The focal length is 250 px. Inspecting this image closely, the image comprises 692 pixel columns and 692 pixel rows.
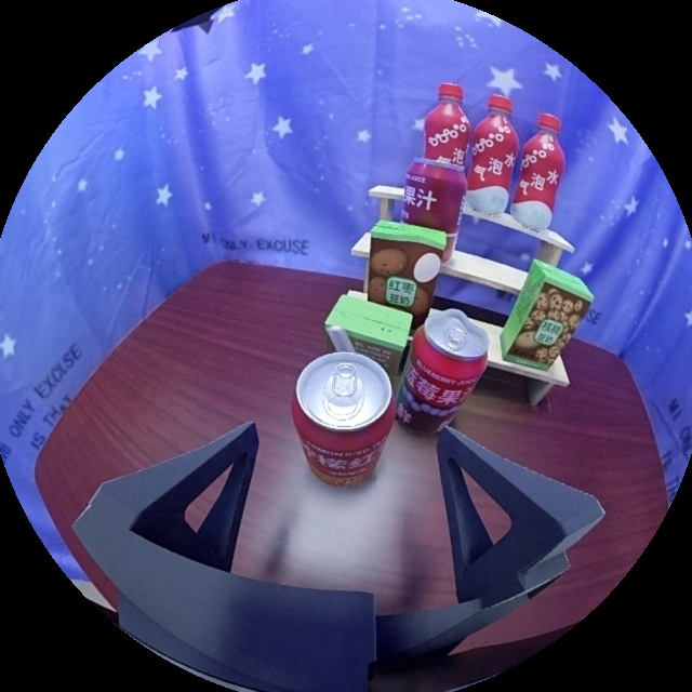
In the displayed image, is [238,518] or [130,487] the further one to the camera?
[238,518]

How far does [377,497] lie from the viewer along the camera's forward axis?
191mm

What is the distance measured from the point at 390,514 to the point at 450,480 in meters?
0.128

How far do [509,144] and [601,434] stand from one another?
403 mm

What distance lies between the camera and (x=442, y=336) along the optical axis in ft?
0.581

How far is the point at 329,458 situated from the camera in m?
0.140

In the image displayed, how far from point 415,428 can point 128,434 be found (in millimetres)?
336

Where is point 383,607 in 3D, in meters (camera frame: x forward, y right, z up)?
(0.118, 0.030, -0.207)

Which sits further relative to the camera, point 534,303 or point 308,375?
point 534,303

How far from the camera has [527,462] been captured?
0.665 ft

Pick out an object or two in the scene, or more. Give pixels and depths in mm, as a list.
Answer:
- red can [325,412]: 132 mm
- green drink carton [537,343]: 203 mm
- red bottle [495,151]: 184 mm

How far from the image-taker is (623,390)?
25.5cm

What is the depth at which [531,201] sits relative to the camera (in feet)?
0.678

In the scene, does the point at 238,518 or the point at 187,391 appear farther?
the point at 187,391

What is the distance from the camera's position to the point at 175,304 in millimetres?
398

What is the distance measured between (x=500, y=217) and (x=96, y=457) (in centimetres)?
59.5

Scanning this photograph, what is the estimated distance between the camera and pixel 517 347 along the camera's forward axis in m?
0.216

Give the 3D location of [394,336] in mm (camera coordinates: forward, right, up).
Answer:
(186, 36, 7)
